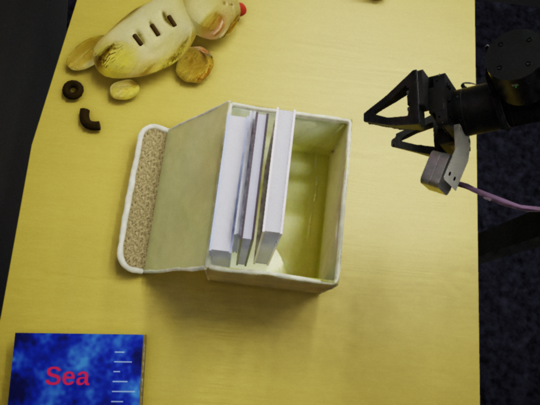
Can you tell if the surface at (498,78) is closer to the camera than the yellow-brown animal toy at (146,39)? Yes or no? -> Yes.
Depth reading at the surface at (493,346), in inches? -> 66.7
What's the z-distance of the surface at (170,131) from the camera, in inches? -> 38.4
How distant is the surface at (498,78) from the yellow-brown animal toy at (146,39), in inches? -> 24.4
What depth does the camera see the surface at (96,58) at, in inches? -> 37.9
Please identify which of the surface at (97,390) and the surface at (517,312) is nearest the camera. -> surface at (97,390)
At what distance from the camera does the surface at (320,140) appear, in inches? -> 36.7
